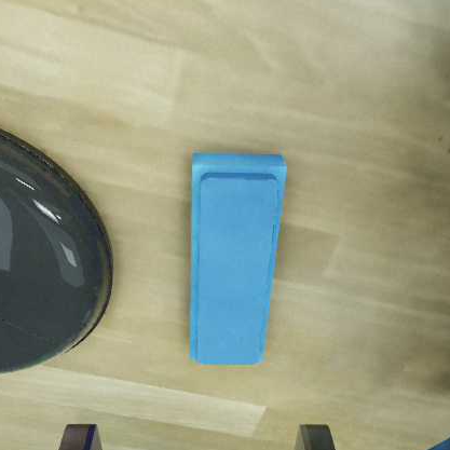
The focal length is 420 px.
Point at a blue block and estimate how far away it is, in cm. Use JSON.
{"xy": [250, 183], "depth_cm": 13.8}
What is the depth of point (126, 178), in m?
0.154
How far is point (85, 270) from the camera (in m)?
0.156
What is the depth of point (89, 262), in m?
0.156
